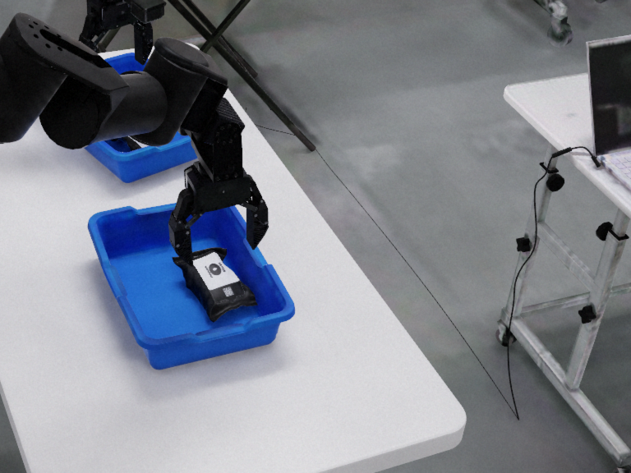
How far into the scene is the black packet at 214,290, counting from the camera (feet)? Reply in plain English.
In camera coordinates, the black packet at 214,290 has a depth of 5.3 feet.
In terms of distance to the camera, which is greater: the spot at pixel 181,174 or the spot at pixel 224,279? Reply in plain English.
From the camera's viewpoint, the farther of the spot at pixel 181,174 and the spot at pixel 224,279 is the spot at pixel 181,174.
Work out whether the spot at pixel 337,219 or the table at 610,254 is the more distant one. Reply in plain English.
Of the spot at pixel 337,219 and the table at 610,254, the one with the larger depth is the spot at pixel 337,219.
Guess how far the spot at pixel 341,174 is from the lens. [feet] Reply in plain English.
The spot at pixel 341,174 has a depth from the camera of 10.9 feet.
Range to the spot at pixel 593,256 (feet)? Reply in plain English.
The camera sees the spot at pixel 593,256 at a depth of 10.1 feet.
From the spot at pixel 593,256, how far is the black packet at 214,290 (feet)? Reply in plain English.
Measured point to point, the spot at pixel 593,256 and the black packet at 214,290 are 5.8 feet apart.
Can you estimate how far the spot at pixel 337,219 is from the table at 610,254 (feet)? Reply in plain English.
From the table at 610,254 to the spot at pixel 337,219 it is 3.4 feet.
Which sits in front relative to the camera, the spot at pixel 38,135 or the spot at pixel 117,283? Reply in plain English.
Out of the spot at pixel 38,135 and the spot at pixel 117,283, closest to the camera is the spot at pixel 117,283.
